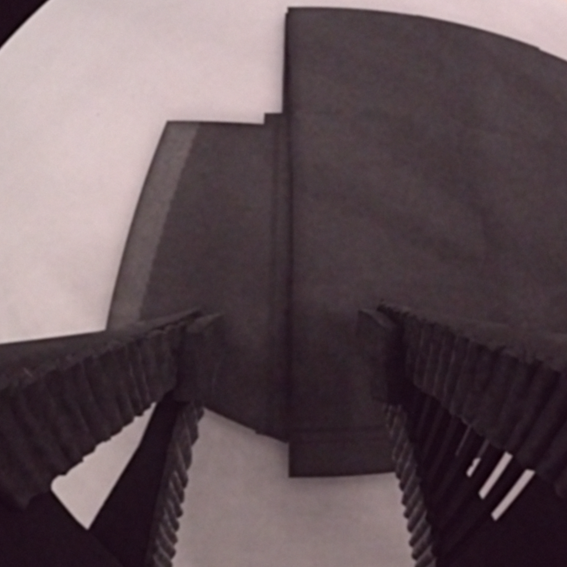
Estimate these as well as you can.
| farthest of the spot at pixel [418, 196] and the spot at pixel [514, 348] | the spot at pixel [418, 196] |
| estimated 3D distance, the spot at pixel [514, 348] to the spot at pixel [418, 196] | 9 centimeters |
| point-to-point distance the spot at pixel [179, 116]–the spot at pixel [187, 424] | 12 centimeters |
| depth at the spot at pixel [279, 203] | 11 centimeters |
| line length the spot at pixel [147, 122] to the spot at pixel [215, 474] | 15 centimeters |
